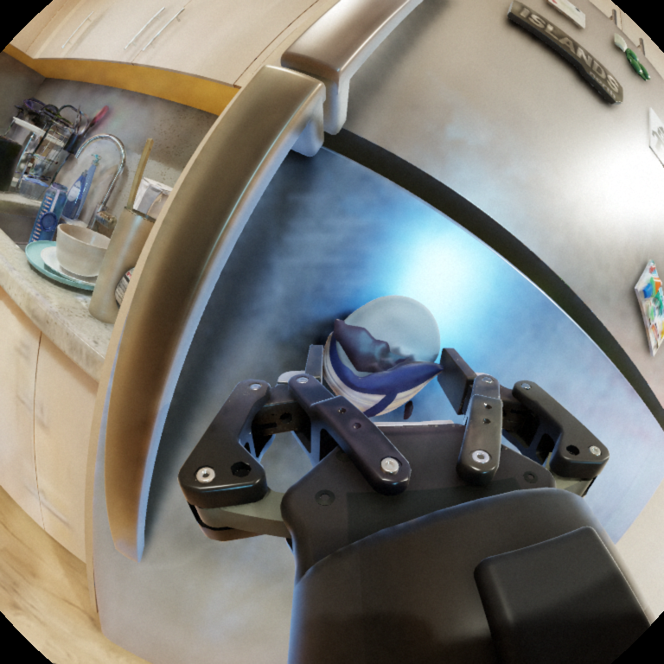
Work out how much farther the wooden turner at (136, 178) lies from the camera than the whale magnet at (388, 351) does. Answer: 20.5 centimeters
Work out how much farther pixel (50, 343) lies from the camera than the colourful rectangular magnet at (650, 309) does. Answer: 19.3 centimeters
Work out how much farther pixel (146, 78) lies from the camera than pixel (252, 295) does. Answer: 45.0 centimeters
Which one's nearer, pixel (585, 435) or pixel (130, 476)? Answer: pixel (585, 435)
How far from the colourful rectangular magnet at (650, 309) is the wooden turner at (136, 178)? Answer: 68.4 centimeters
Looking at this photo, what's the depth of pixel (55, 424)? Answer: 38.3 centimeters
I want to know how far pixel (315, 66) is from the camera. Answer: 9.6 centimeters
